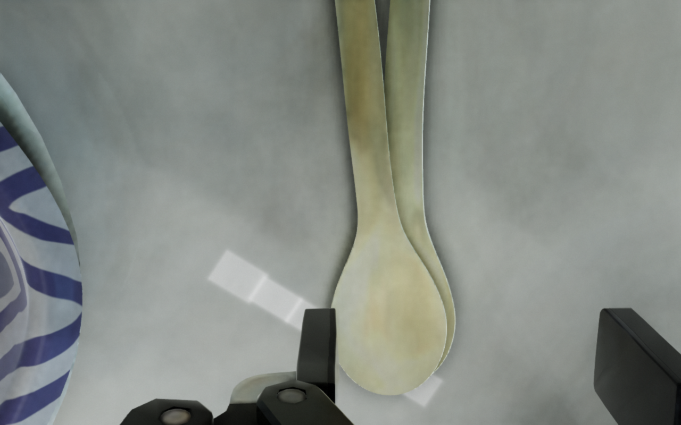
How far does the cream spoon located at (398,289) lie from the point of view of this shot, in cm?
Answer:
21.8 cm
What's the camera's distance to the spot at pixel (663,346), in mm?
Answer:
142 mm
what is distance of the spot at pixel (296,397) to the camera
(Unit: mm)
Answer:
118 mm
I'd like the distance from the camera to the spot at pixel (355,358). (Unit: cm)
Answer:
21.7 cm
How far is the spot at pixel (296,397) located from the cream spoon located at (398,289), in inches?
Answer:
4.1 in
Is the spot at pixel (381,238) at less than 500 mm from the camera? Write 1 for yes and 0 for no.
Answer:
1
